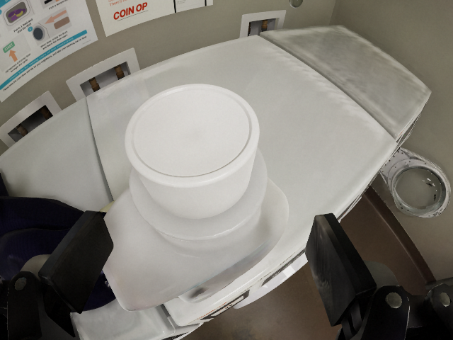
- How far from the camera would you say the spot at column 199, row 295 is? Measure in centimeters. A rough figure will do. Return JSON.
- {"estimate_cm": 14}
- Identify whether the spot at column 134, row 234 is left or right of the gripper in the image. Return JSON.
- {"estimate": "left"}
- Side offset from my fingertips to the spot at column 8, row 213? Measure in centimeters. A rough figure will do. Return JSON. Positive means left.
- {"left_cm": 35}
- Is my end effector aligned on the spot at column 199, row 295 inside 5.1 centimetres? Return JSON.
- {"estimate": false}
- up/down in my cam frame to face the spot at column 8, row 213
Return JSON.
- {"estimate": "down"}
